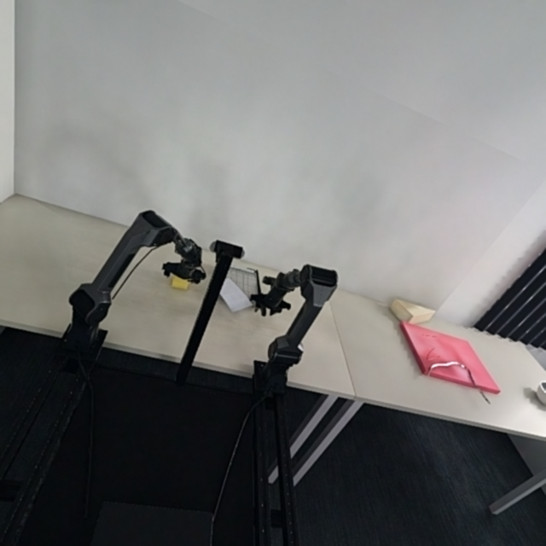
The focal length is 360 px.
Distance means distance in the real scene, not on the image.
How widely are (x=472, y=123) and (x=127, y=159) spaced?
144.3 cm

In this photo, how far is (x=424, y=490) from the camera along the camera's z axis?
2.036 m

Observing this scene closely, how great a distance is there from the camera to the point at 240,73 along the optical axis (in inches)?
53.33

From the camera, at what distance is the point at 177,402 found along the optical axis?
1052mm

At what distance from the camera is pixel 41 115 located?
142.5 centimetres

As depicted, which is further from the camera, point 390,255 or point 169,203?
point 390,255

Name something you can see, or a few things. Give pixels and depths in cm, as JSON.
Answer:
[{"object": "white paper", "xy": [229, 289], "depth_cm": 150.5}, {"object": "beige block", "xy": [411, 315], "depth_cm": 186.6}]

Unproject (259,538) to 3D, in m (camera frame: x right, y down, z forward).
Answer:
(-0.030, 0.609, 0.831)

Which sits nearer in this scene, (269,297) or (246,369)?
(246,369)

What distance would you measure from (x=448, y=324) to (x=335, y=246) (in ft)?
2.820

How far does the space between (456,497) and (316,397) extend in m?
0.947

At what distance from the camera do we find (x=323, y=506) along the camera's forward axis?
1.746m

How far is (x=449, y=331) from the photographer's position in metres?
2.029

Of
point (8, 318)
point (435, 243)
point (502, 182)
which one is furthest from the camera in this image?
point (435, 243)

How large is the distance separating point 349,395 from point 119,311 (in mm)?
871

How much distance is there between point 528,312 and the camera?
208.6 centimetres

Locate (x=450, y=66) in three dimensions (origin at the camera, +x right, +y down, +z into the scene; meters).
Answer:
(0.668, -0.781, 1.368)

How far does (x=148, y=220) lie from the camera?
3.274 ft
